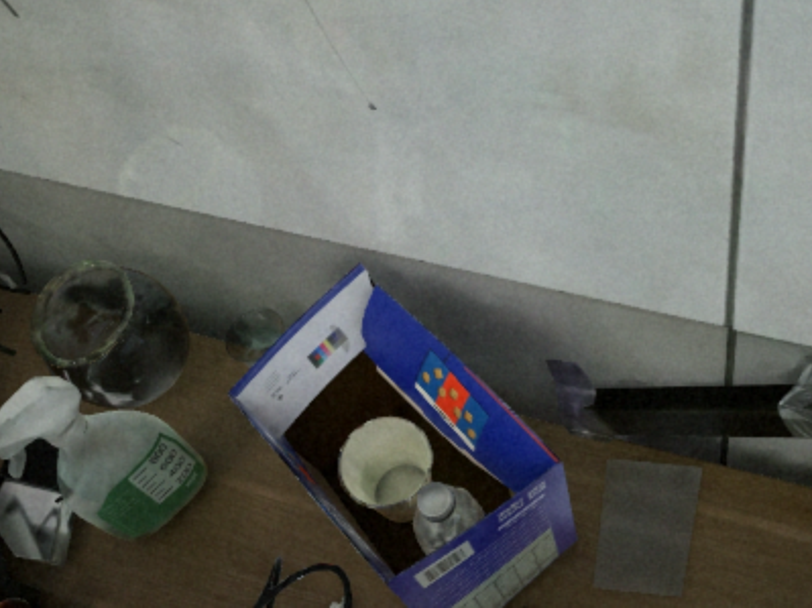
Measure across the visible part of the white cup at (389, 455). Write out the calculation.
Physical size ≈ 8.8 cm
Opposite edges: (365, 505), (408, 420)
Size in pixels = √((408 - 365)² + (505 - 420)²) = 95 px
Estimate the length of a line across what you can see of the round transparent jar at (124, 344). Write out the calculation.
Physical size ≈ 17.2 cm
Opposite edges: (49, 282), (173, 384)
Size in pixels = √((173 - 49)² + (384 - 282)²) = 161 px
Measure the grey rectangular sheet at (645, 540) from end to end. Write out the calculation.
Physical size ≈ 12.5 cm
Opposite edges: (640, 591), (654, 463)
Size in pixels = √((654 - 640)² + (591 - 463)²) = 129 px
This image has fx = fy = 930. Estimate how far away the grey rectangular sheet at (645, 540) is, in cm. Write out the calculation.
Distance = focal length × physical size / size in pixels = 930 × 12.5 / 129 = 90.1 cm
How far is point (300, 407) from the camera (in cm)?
83.6
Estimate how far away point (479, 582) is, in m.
0.80
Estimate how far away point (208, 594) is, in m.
0.95
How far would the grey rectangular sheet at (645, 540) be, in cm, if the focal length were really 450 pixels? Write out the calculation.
Distance = focal length × physical size / size in pixels = 450 × 12.5 / 129 = 43.6 cm
